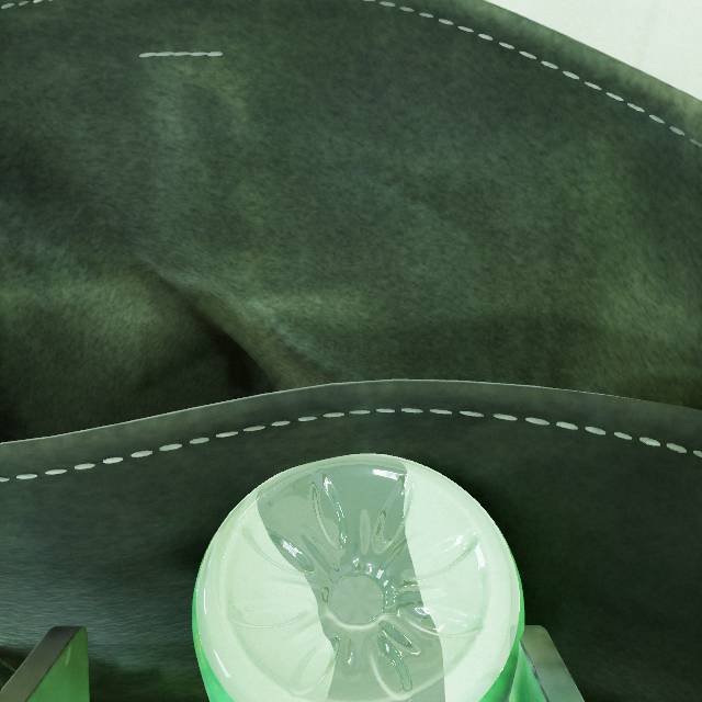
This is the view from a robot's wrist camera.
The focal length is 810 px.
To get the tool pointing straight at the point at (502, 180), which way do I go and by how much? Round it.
6cm to the right and 11cm up
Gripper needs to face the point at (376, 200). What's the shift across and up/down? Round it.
2cm to the right and 10cm up
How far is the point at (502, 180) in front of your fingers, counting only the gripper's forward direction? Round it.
about 8cm
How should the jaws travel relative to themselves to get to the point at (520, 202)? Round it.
6cm to the right, 10cm up and 9cm forward
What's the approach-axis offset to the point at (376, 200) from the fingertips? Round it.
about 11cm
